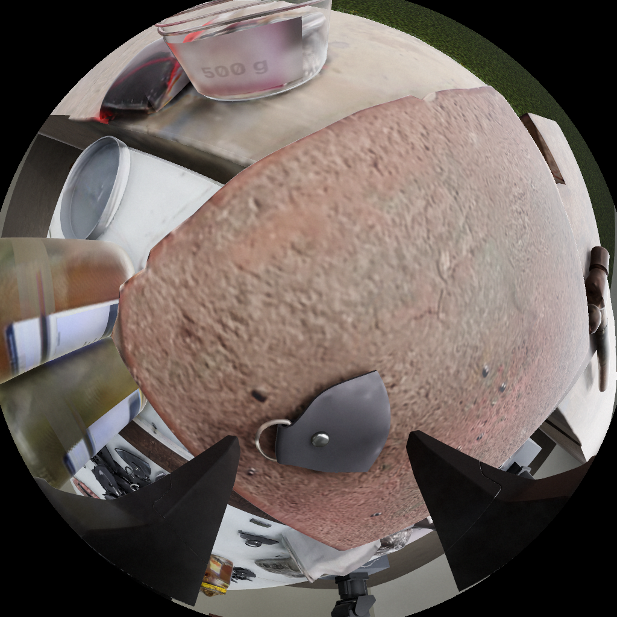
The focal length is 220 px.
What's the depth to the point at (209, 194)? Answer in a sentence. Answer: Looking through the camera, the point at (209, 194) is about 13.1 centimetres away.
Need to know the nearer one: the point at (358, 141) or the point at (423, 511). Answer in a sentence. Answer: Comparing the point at (358, 141) and the point at (423, 511), the smaller distance from the camera belongs to the point at (358, 141).
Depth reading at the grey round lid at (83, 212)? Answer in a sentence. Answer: Along the camera's viewing axis, the grey round lid at (83, 212) is 12.6 centimetres out.
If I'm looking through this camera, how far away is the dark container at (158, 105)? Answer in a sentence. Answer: In camera coordinates, the dark container at (158, 105) has a depth of 9.5 centimetres.
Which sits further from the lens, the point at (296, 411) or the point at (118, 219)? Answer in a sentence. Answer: Checking the point at (118, 219) against the point at (296, 411), the farther from the camera turns out to be the point at (118, 219).
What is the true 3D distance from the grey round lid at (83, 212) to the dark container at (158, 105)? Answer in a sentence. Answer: The distance of the grey round lid at (83, 212) from the dark container at (158, 105) is about 12.9 centimetres.
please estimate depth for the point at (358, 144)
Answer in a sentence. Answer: The z-distance from the camera to the point at (358, 144) is 7.5 centimetres.
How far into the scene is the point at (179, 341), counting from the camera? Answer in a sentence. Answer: From where the picture was taken, the point at (179, 341) is about 8.5 centimetres away.
